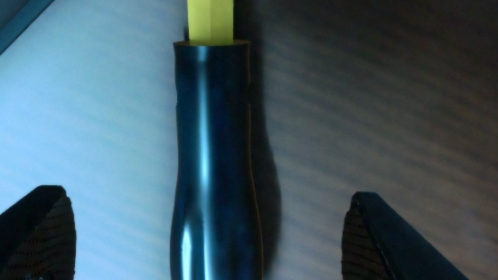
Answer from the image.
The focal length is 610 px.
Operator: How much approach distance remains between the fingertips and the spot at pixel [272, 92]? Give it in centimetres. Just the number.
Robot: 5.4
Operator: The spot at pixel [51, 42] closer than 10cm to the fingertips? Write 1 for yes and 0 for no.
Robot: 1
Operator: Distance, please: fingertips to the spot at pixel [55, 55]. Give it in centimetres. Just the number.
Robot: 7.0
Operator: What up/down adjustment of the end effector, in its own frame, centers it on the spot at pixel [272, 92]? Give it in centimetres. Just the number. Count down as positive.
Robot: 1.2
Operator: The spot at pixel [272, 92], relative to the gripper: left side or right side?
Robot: right
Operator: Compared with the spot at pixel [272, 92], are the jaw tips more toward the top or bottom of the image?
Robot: bottom
